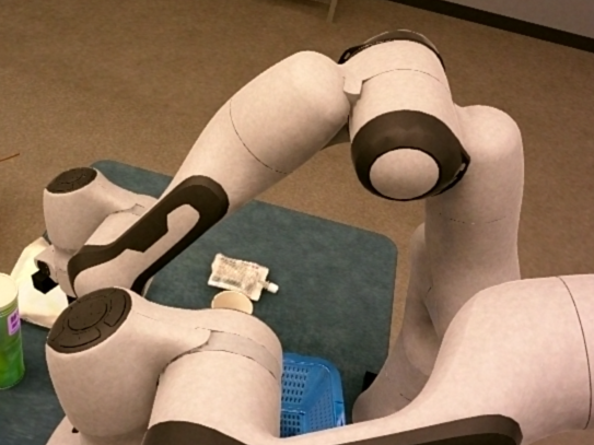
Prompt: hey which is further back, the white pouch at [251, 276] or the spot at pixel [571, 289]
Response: white pouch at [251, 276]

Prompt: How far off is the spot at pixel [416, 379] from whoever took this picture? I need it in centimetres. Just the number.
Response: 105.6

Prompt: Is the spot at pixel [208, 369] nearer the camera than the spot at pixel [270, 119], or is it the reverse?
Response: spot at pixel [208, 369]

